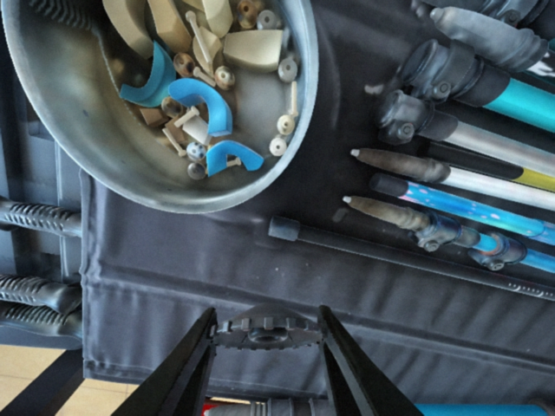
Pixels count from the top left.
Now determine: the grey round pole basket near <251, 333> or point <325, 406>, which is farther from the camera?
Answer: Looks like point <325, 406>.
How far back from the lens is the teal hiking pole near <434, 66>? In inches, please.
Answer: Somewhere near 4.4 inches.
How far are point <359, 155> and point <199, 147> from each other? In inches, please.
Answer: It comes to 4.7 inches.
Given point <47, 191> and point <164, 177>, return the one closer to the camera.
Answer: Pretty sure it's point <164, 177>.
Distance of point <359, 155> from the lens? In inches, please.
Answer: Maybe 5.3 inches.
